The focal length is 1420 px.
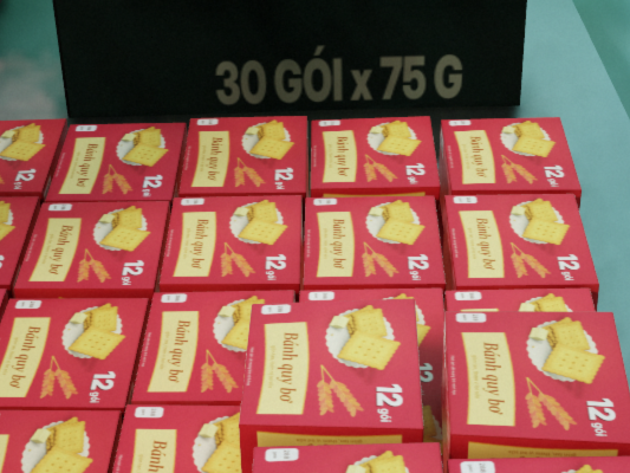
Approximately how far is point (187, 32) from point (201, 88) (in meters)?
0.058

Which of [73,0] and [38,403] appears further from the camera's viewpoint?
[73,0]

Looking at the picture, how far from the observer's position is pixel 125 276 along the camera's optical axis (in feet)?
3.022

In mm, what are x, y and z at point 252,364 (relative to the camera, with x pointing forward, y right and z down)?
(745, -33, 67)

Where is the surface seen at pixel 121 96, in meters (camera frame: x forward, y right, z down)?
(1.336, -0.183, -0.132)

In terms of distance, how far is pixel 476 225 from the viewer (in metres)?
0.959

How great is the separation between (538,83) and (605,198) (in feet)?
0.702

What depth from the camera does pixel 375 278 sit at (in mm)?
911

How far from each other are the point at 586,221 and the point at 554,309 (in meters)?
0.320

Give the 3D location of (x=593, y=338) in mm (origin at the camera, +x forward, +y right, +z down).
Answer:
(757, 148, 54)

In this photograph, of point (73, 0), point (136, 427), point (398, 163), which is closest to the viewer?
point (136, 427)

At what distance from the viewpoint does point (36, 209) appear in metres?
0.995

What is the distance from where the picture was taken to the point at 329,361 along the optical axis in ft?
2.442

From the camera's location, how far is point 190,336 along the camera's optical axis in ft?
2.846

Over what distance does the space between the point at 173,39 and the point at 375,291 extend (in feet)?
1.598

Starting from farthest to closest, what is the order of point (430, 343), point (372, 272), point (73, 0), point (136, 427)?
point (73, 0), point (372, 272), point (430, 343), point (136, 427)

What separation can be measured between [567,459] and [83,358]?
0.313 metres

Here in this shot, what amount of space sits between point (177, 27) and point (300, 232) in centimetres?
40.1

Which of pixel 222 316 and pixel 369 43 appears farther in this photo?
pixel 369 43

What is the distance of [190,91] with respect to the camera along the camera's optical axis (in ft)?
4.375

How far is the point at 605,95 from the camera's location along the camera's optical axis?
4.480 feet

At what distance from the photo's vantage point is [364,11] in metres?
1.289

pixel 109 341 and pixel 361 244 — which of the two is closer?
pixel 109 341
